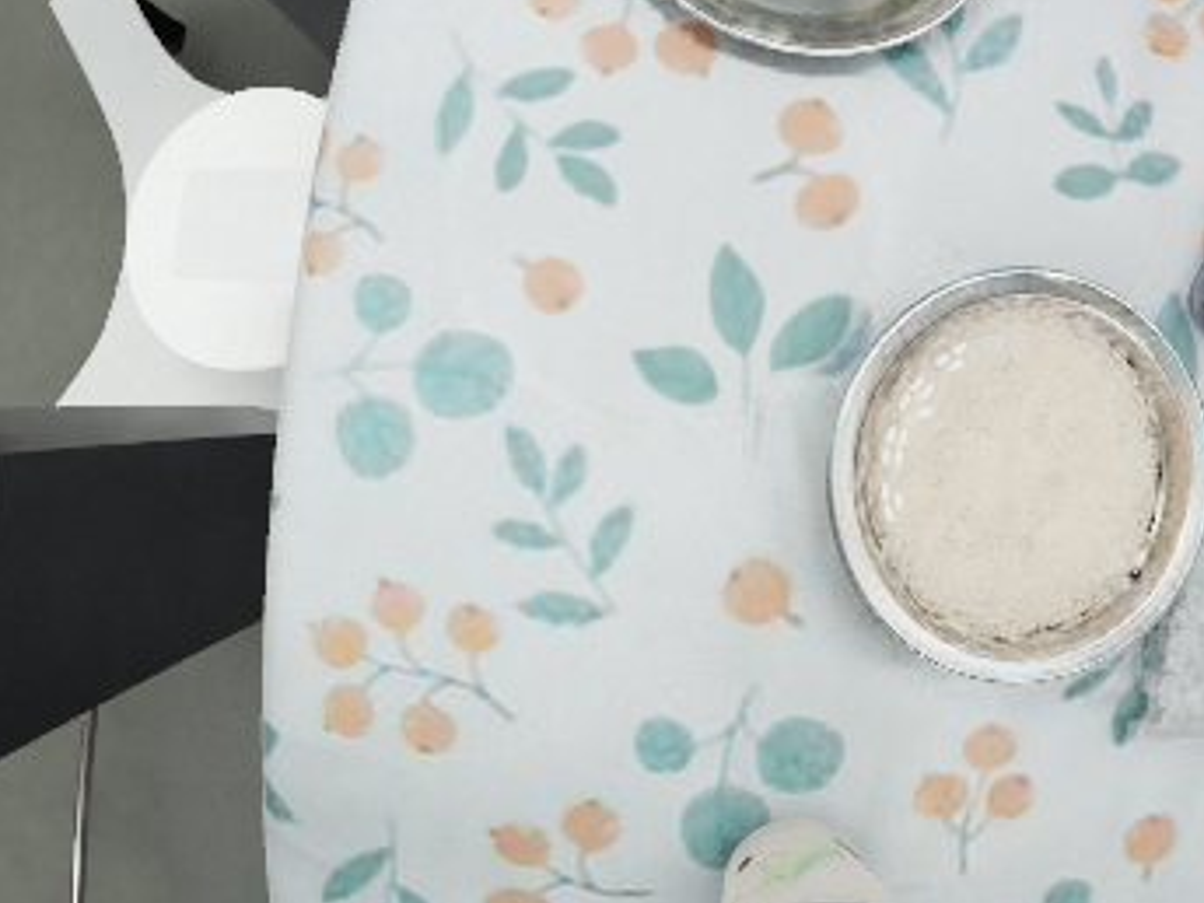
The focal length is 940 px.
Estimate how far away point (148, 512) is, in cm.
45.4
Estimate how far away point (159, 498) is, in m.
0.463
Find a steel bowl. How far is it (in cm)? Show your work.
Location: (1079, 652)
Opposite edges: (1020, 266), (1020, 685)
Apparent size = 685 − 266 = 419 px
Real size ≈ 13.4 cm
Depth = focal length × real size / apparent size = 940 × 13.4 / 419 = 30.1 cm
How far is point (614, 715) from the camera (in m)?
0.328
